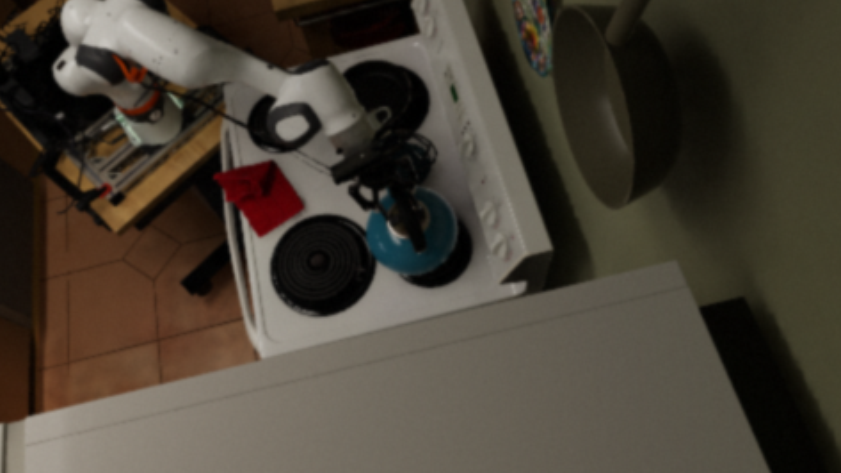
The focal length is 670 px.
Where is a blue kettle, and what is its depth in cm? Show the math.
Location: (409, 262)
Edges: (366, 230), (456, 230)
Size in the image = 456 − 366 = 90 px
True size ≈ 19.7 cm
Distance from the camera = focal length × true size ÷ size in the image = 670 × 19.7 ÷ 90 = 146.7 cm
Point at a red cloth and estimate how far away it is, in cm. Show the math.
Location: (260, 201)
Edges: (238, 206), (284, 175)
Size in the image = √((284 − 238)² + (206 − 175)²) = 55 px
True size ≈ 13.4 cm
Distance from the camera = focal length × true size ÷ size in the image = 670 × 13.4 ÷ 55 = 163.2 cm
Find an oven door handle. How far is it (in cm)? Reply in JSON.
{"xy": [232, 221], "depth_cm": 170.0}
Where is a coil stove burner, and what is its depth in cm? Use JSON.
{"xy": [317, 260], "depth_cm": 153.4}
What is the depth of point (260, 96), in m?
1.764
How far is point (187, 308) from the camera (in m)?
2.524
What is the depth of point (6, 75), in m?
2.036
